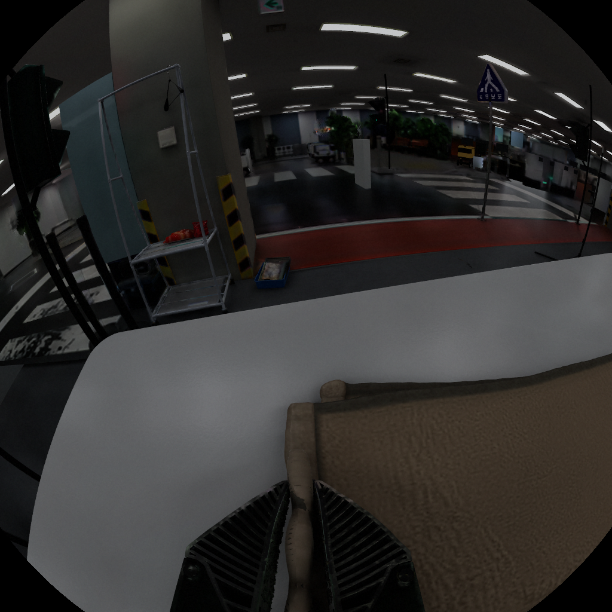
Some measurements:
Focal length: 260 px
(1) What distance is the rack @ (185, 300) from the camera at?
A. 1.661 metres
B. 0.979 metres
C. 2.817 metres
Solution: A.
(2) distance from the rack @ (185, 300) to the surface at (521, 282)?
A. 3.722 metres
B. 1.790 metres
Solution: B.
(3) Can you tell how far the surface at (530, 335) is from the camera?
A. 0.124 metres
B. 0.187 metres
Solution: B.
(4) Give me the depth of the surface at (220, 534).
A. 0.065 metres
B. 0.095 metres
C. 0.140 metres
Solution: A.
